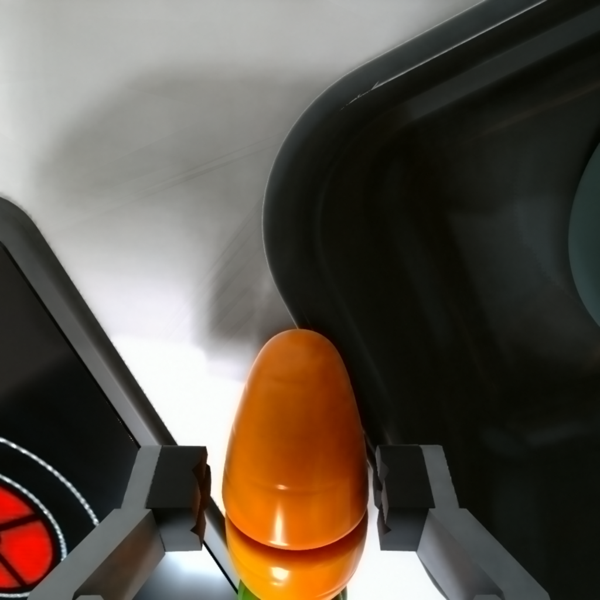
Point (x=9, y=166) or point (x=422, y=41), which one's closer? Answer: Point (x=422, y=41)
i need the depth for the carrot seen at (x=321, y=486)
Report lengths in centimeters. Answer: 11.0 centimetres
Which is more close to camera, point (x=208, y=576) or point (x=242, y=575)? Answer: Point (x=242, y=575)
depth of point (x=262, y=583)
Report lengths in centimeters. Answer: 12.0 centimetres
